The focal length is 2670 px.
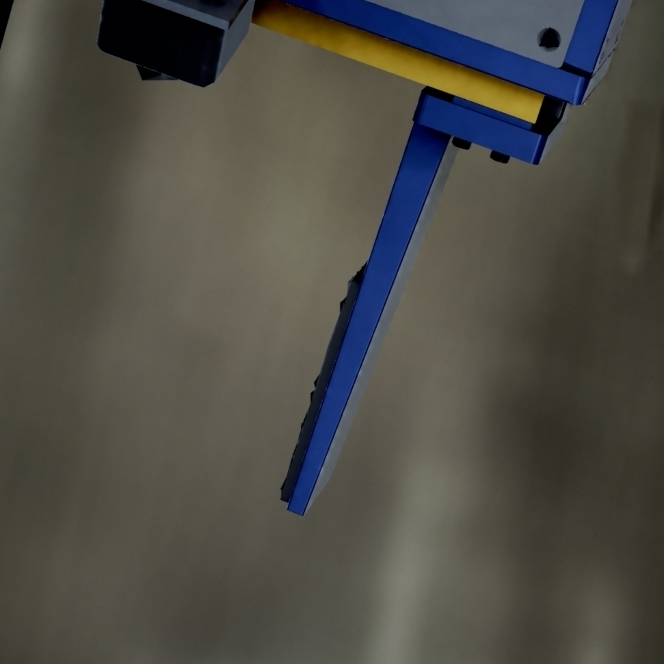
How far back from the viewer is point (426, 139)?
0.526 metres

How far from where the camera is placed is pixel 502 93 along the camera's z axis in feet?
1.695

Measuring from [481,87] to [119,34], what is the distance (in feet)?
0.236

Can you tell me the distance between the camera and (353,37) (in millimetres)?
520

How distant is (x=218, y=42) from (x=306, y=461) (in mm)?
99

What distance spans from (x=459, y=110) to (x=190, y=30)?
59 millimetres

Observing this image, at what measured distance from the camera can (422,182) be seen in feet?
1.734

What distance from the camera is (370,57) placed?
520 millimetres

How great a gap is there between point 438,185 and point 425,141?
0.018 meters

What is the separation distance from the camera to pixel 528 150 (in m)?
0.517

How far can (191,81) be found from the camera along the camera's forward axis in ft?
1.636

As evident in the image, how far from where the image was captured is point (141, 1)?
0.491 metres

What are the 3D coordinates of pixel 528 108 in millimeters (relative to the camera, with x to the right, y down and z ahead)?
(38, -43, 516)

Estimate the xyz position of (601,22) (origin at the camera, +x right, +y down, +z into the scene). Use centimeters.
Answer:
(5.1, -5.8, 50.5)

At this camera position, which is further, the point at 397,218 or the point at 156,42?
the point at 397,218

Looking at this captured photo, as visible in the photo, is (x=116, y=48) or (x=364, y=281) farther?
(x=364, y=281)

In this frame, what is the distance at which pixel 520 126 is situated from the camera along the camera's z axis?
517 mm

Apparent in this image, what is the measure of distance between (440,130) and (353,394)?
0.206 feet

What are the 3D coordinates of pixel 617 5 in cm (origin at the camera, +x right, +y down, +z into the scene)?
(5.4, -6.2, 50.4)

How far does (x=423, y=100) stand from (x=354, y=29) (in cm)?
1.9
